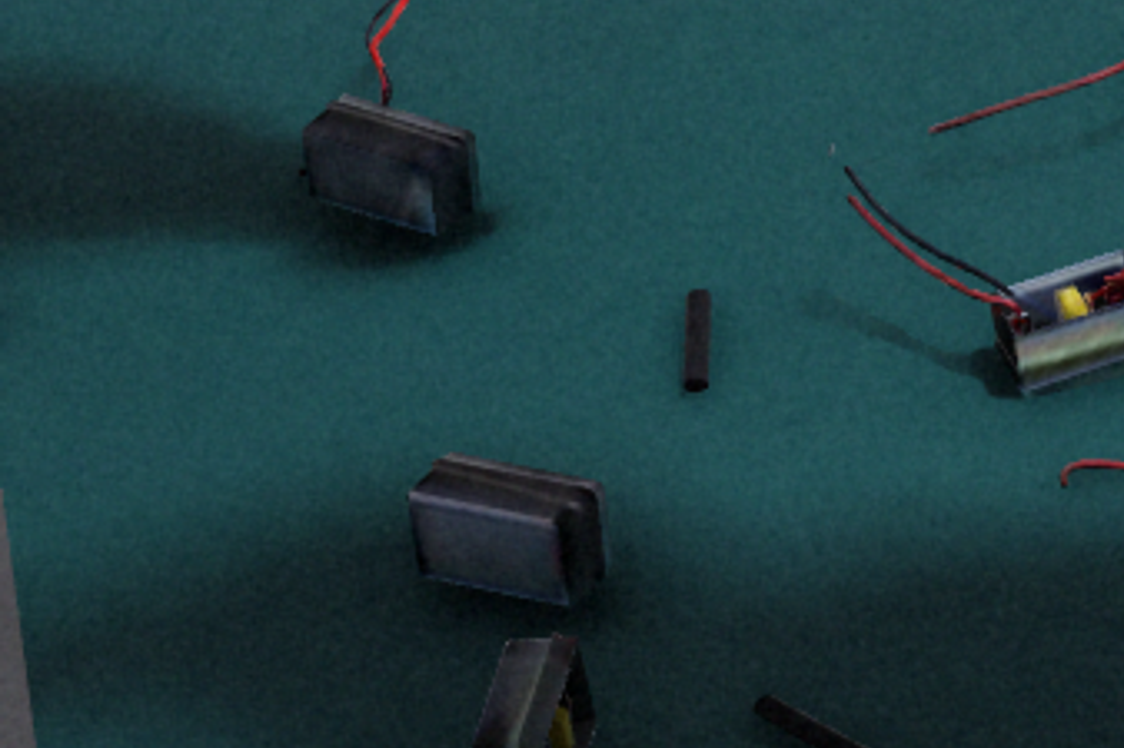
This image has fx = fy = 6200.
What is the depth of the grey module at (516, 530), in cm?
153.5
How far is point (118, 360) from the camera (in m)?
1.667
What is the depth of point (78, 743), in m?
1.505
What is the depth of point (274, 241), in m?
1.719
